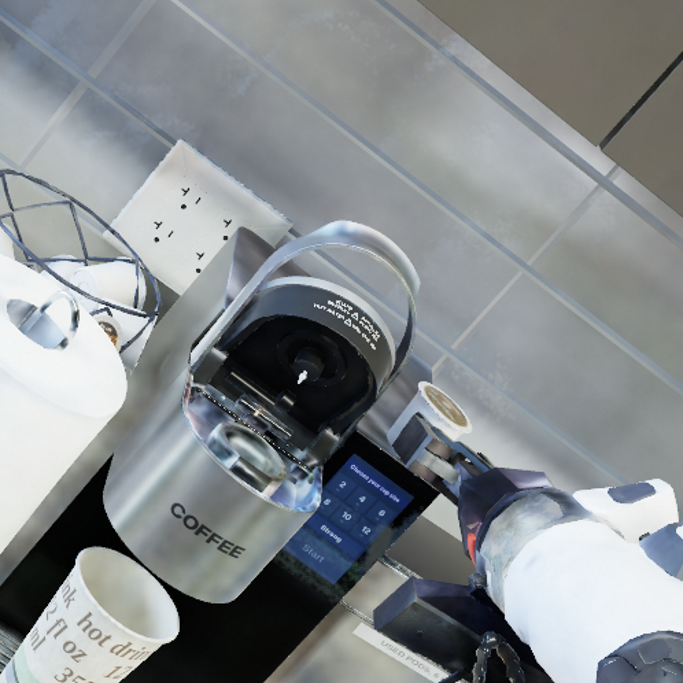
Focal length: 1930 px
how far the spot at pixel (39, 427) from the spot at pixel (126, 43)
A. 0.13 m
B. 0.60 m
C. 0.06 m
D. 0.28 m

B

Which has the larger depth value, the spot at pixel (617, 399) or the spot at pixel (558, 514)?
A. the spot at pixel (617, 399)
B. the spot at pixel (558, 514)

A

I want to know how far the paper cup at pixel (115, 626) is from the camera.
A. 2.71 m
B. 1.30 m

B

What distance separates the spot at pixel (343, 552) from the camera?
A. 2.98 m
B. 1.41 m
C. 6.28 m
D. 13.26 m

B

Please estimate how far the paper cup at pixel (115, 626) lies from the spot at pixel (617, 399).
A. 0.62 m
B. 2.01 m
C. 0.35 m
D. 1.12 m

A

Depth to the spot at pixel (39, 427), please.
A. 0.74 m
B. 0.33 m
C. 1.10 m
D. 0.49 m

C

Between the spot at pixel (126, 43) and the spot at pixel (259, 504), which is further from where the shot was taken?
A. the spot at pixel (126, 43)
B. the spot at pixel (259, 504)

A

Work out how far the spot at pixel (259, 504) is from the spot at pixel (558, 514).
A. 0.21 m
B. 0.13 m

A

